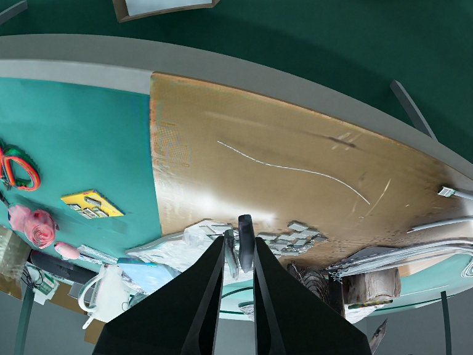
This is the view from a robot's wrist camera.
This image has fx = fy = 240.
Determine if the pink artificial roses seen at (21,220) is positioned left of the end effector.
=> Yes.
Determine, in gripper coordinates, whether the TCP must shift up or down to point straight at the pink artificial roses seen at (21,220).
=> Down.
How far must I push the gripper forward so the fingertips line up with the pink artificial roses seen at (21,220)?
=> Approx. 0.066 metres.
